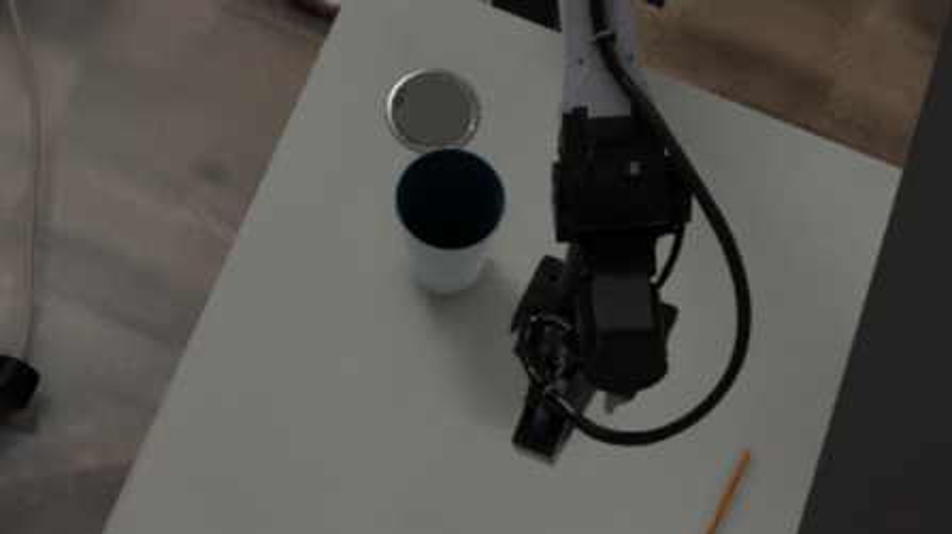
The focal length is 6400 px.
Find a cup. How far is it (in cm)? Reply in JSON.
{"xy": [463, 198], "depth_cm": 457.3}
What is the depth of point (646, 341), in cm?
419.7
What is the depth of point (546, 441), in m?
4.289
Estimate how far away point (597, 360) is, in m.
4.210
